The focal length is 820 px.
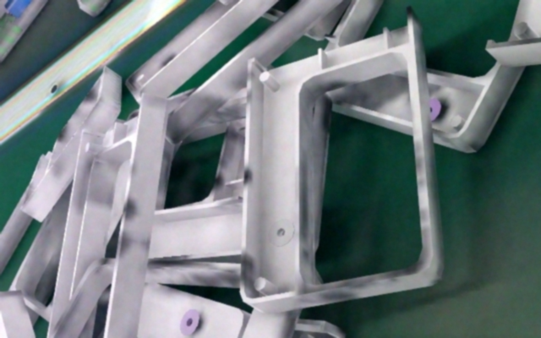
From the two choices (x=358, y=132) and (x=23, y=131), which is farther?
(x=23, y=131)

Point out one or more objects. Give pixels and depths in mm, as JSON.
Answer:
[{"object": "white conveyor rail", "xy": [24, 102], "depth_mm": 536}]

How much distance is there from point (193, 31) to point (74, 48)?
176mm

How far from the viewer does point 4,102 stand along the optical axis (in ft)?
1.840

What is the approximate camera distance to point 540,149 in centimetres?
24.6

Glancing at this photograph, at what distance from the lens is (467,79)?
10.34 inches

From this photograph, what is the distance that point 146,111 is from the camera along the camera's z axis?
29.9cm

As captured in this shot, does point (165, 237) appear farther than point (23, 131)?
No

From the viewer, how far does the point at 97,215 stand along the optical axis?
1.073 feet

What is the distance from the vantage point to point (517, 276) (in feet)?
0.765

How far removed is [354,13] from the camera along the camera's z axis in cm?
31.9

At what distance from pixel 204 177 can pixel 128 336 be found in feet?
0.324

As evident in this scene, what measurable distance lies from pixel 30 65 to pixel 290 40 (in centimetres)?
30.6

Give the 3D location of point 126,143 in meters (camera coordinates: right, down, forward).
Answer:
(-0.054, -0.010, 0.306)

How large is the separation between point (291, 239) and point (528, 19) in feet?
0.330

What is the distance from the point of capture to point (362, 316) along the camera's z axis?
0.266 metres

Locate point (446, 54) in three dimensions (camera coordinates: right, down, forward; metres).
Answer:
(0.062, -0.040, 0.290)

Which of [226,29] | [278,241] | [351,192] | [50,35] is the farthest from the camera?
[50,35]
